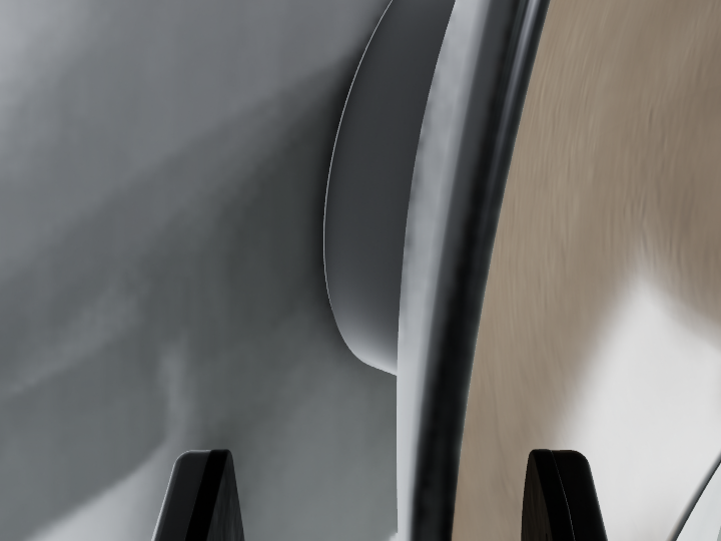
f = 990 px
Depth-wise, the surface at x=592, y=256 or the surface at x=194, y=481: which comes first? the surface at x=194, y=481
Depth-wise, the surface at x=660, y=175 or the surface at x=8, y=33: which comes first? the surface at x=8, y=33
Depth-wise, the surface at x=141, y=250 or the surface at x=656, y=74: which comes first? the surface at x=141, y=250
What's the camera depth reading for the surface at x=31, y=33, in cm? about 11.0 centimeters
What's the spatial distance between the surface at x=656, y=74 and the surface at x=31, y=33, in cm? about 15.4 centimeters
